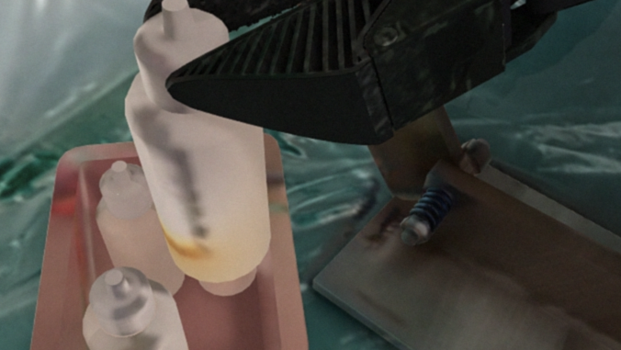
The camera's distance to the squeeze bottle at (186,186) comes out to 18.1 cm.
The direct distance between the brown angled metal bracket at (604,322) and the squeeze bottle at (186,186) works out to 25.3 cm.
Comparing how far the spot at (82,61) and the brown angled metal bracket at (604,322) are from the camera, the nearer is the brown angled metal bracket at (604,322).
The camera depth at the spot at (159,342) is 26.4 cm.
